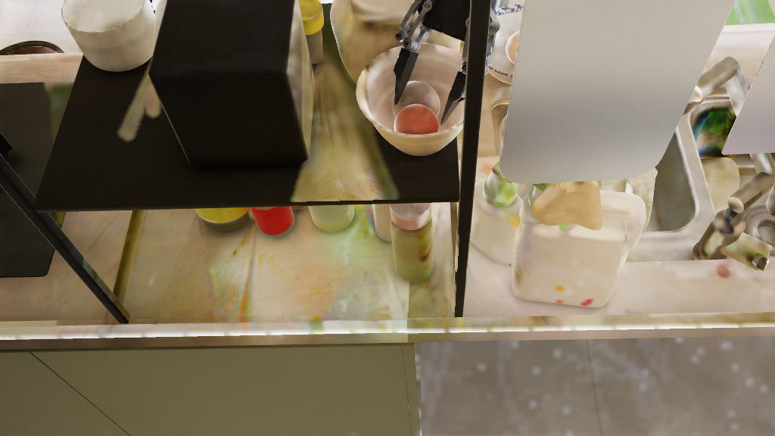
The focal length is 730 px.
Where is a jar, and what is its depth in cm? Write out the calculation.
Position in the image: (419, 238)
Opposite edges: (392, 243), (432, 241)
Apparent span = √((432 − 392)² + (243 − 241)²) = 40 px
Actual span ≈ 5.7 cm
Distance from the camera = focal length × actual span / apparent span = 730 × 5.7 / 40 = 104.0 cm
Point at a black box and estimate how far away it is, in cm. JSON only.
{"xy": [257, 64], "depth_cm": 71.3}
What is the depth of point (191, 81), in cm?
71.7
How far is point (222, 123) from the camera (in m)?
0.770
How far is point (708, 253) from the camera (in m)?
1.077
